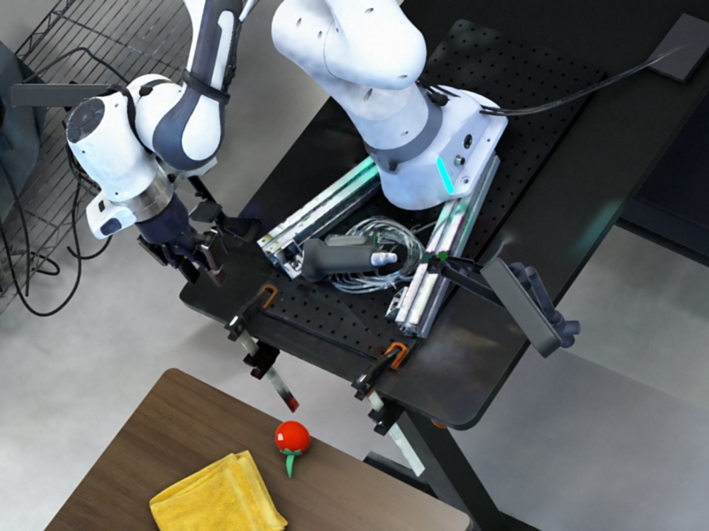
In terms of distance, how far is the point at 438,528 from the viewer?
4.334 metres

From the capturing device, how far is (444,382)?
439.3 centimetres

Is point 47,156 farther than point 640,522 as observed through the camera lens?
Yes

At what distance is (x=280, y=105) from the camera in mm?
5897

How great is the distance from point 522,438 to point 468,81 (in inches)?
32.13

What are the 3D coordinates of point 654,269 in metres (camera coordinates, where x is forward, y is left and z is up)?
(5.340, -0.543, -0.008)

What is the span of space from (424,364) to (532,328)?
1.475 feet

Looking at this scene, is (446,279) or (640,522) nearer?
(446,279)

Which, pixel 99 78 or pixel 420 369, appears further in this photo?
pixel 99 78

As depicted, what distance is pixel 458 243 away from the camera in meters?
4.494

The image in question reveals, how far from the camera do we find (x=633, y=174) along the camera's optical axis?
4.490 meters

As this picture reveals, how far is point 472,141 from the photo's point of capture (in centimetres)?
453.1

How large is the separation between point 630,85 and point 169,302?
1.413 m

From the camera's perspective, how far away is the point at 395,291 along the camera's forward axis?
4507 mm

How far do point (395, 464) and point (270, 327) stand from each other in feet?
2.338

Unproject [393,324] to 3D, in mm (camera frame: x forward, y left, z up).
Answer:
(4471, -59, -90)

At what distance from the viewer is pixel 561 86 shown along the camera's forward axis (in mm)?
4623
